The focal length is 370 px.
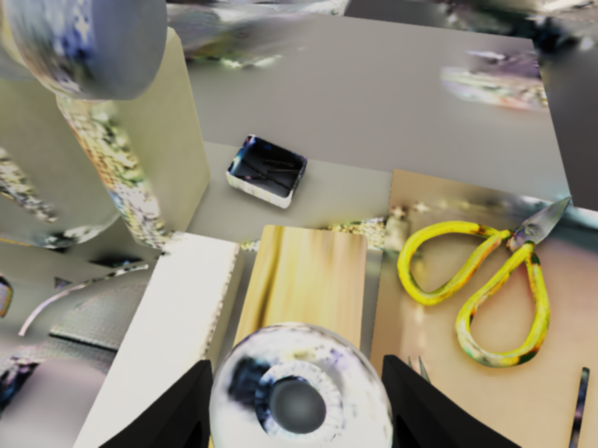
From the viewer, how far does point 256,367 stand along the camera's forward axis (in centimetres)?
8.5

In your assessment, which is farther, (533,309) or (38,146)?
(533,309)

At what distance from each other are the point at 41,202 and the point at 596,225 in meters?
0.40

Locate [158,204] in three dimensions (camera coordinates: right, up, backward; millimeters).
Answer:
(-90, 12, -235)

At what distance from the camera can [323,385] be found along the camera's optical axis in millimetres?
79

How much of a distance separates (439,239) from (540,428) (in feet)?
0.43

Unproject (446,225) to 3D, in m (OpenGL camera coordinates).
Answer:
(0.111, -0.001, -0.275)

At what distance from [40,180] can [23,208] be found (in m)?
0.03

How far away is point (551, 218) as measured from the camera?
0.29m

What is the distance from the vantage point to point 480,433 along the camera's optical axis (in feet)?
0.20

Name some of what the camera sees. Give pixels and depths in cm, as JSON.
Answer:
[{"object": "yellow handled scissors", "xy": [516, 242], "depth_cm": 27.5}, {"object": "thin curved strip", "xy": [81, 285], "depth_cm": 25.9}, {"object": "thin dark rod", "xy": [582, 386], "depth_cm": 22.1}]

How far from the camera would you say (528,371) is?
0.750 feet

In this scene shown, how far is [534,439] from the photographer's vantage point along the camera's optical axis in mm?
208

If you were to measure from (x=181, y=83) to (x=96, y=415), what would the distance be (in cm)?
19.5

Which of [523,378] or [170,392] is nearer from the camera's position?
[170,392]

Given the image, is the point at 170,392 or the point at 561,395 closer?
the point at 170,392

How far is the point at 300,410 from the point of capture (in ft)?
0.29

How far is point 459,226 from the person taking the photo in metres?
0.28
